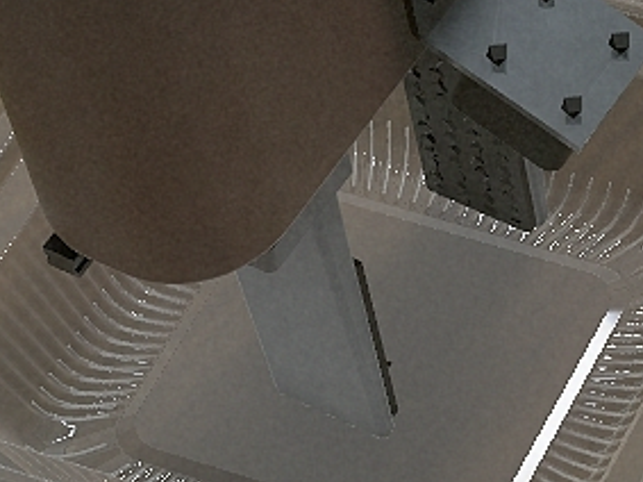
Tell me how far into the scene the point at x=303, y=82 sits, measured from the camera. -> 85.1 cm
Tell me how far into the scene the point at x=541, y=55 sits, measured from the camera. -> 87.8 cm
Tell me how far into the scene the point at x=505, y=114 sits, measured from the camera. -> 88.1 cm
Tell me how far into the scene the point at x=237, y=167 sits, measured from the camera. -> 84.5 cm
